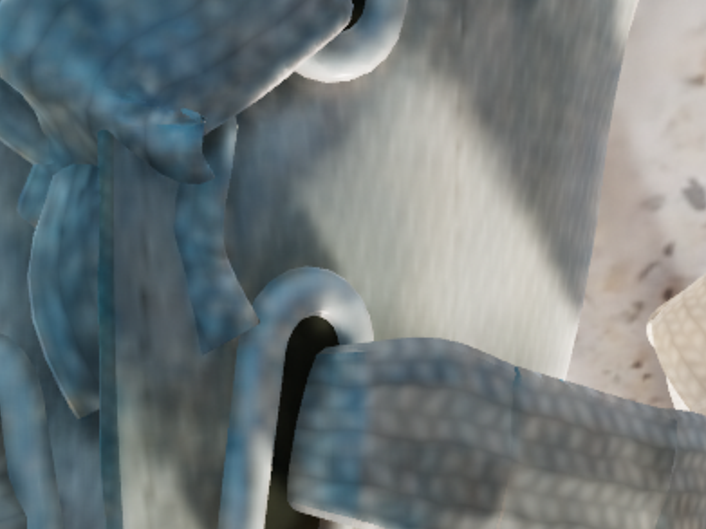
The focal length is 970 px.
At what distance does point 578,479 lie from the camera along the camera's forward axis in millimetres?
64

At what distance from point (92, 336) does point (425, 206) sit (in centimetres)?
2.4

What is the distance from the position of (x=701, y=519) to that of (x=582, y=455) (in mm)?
17

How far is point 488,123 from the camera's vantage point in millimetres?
68

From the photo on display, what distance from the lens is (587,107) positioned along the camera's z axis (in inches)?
3.01

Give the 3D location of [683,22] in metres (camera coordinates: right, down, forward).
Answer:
(0.042, -0.031, 0.131)

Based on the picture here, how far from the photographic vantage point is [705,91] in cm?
13.5

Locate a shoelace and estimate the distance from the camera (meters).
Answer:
(659, 506), 0.070 meters

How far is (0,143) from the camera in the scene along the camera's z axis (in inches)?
2.33

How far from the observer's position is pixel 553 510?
63 millimetres

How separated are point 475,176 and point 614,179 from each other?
0.075m

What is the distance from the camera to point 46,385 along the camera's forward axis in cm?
5.8

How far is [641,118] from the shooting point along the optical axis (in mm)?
135

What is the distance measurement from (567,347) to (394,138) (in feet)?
0.090

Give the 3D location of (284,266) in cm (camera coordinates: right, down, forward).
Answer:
(-0.4, 0.0, 5.7)
